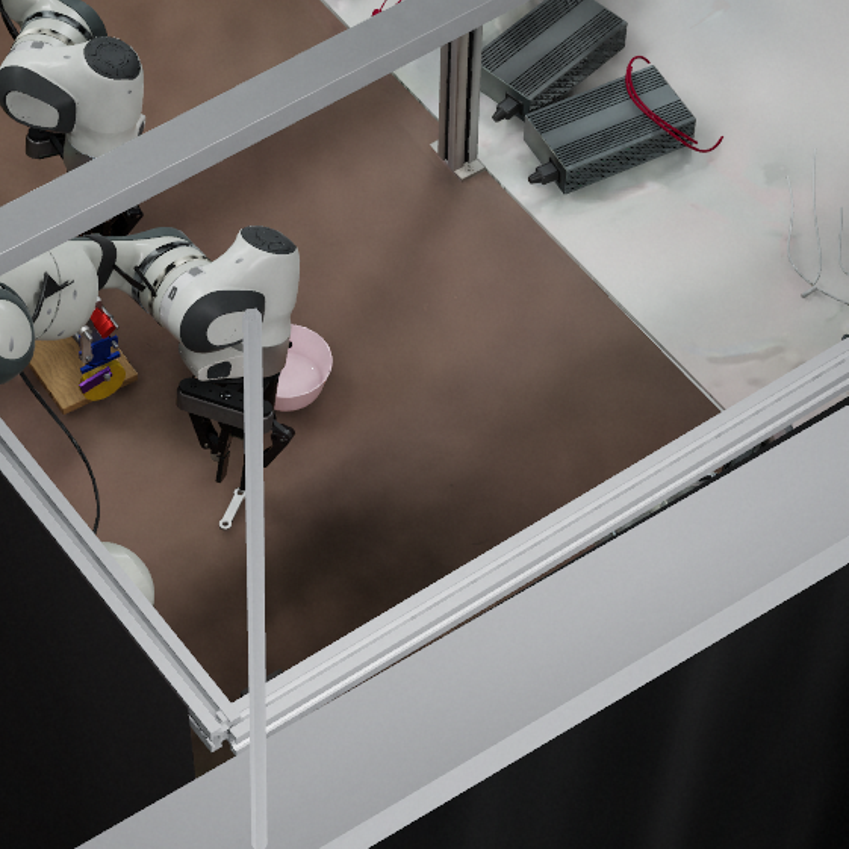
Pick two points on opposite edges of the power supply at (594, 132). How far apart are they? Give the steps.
Physical span ≈ 12.4 cm
Edges: (579, 93), (611, 175)
Apparent span = √((611 - 579)² + (175 - 93)²) = 88 px
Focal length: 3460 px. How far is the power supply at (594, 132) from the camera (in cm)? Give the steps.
Depth = focal length · physical span / apparent span = 3460 · 12.4 / 88 = 487.5 cm
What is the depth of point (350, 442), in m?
4.444
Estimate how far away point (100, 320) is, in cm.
433.0
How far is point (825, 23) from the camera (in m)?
4.887
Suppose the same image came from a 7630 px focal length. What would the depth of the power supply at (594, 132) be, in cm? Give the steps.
Depth = focal length · physical span / apparent span = 7630 · 12.4 / 88 = 1075.1 cm
